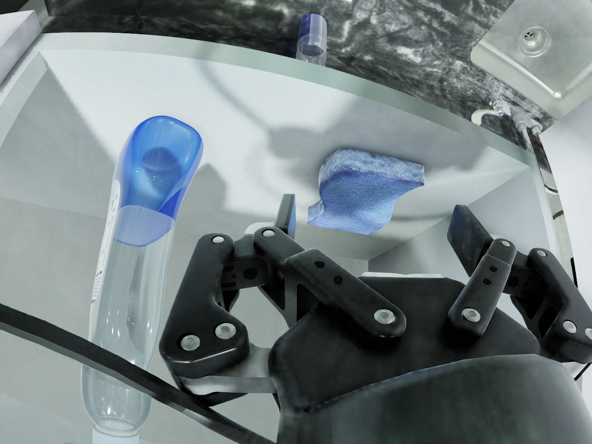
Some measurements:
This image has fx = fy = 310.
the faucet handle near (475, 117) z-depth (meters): 0.66
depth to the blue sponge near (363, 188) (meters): 0.23
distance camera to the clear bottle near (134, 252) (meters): 0.15
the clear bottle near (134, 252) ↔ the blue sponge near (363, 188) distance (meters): 0.16
